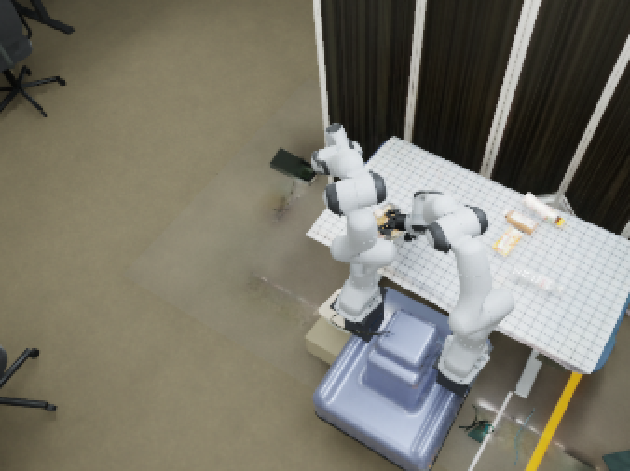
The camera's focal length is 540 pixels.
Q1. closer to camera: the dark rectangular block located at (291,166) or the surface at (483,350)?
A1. The surface at (483,350)

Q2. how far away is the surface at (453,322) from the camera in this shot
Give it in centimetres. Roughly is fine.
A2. 186cm

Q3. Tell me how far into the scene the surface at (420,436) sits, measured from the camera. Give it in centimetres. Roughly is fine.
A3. 235cm

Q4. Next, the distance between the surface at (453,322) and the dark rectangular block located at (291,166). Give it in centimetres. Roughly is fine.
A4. 215cm

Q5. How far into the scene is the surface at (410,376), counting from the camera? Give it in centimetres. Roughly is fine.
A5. 219cm

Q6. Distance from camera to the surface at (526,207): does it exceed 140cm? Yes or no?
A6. Yes

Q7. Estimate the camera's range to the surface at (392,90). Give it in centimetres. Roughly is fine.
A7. 302cm

